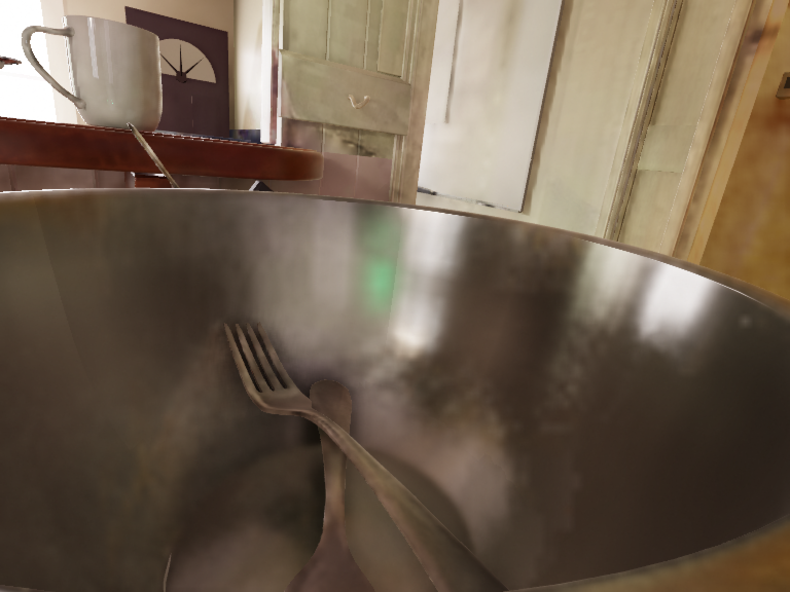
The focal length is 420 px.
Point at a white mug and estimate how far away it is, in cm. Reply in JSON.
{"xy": [106, 74], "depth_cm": 40.9}
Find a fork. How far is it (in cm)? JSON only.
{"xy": [447, 551], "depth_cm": 14.1}
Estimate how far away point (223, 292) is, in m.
0.23
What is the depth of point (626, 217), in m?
1.36
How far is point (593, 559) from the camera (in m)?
0.15
